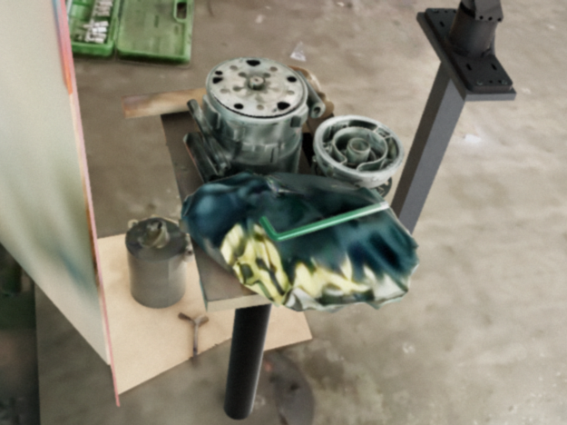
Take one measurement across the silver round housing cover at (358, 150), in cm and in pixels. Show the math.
Physical span ≈ 10.8 cm
Edge pixels: (314, 135), (400, 165)
Apparent span = √((400 - 314)² + (165 - 135)²) = 91 px
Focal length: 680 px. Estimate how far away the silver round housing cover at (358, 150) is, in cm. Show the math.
Depth = focal length × physical span / apparent span = 680 × 10.8 / 91 = 80.7 cm
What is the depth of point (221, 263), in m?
0.70
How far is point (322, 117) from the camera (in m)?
0.88
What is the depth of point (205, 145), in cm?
75.2
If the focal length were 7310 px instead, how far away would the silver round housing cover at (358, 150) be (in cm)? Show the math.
Depth = focal length × physical span / apparent span = 7310 × 10.8 / 91 = 867.6 cm
